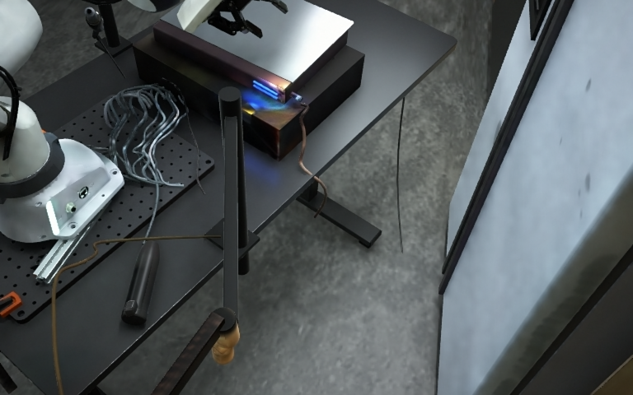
Operator: Measure the dark grey cylinder located at (136, 293) to pixel (255, 238), straight line. I need it in millimeters. Write numbers in words.
Robot: Two hundred thirty-two millimetres
Operator: Measure pixel (536, 357) to pixel (233, 76), straight line. I need it in millimeters. Write numbers in words.
Robot: Seven hundred eighty-five millimetres
Operator: Measure pixel (228, 345) to pixel (75, 288), straight line. I need it in millimeters. Write numbers in words.
Robot: Four hundred ninety-six millimetres
Operator: Measure pixel (149, 357) to pixel (532, 64), straight line. I need it in millimeters. Write numbers in words.
Robot: One thousand three hundred sixteen millimetres
Operator: I'd like the distance from the camera to the dark grey cylinder located at (136, 293). I need it in millimeters. Write numbers in words.
Robot: Nine hundred ninety millimetres
Operator: Say which is more distant from the camera: pixel (149, 357) or pixel (75, 288).
Robot: Pixel (149, 357)
Operator: Depth-wise, pixel (228, 345) or pixel (536, 357): which comes first?
Robot: Pixel (228, 345)
